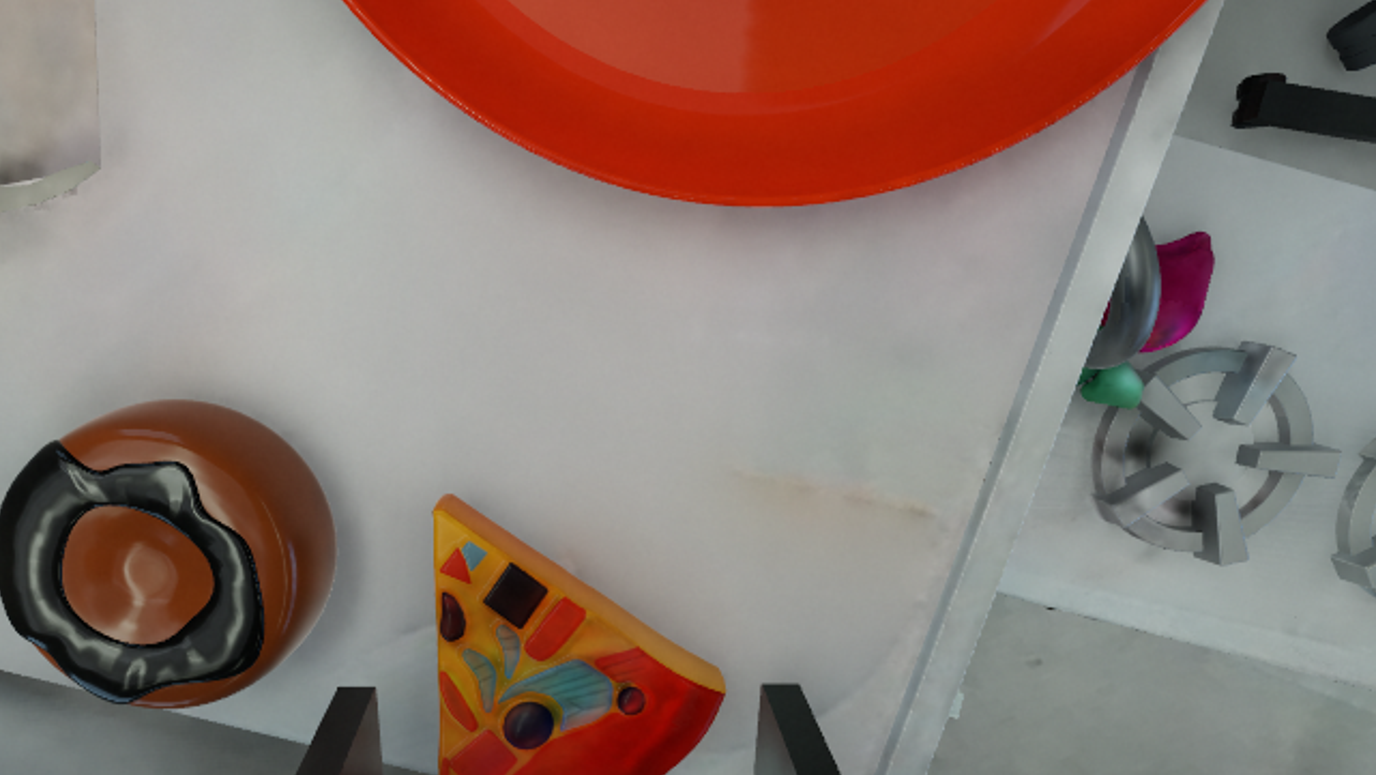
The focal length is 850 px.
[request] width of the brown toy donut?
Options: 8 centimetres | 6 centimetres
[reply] 6 centimetres
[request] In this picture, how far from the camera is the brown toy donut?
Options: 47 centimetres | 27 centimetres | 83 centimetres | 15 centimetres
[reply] 15 centimetres
